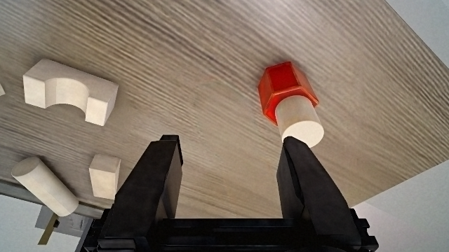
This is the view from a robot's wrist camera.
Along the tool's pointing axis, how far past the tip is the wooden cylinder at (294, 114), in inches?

1.9 inches

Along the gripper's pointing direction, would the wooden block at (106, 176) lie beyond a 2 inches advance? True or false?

true

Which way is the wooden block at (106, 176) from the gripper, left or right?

left

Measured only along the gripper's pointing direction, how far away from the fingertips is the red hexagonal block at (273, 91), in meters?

0.071 meters

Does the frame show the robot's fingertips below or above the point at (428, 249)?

above

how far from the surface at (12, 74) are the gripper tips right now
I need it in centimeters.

21.8 centimeters

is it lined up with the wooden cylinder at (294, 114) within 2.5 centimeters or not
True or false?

false

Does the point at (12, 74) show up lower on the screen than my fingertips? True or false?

false

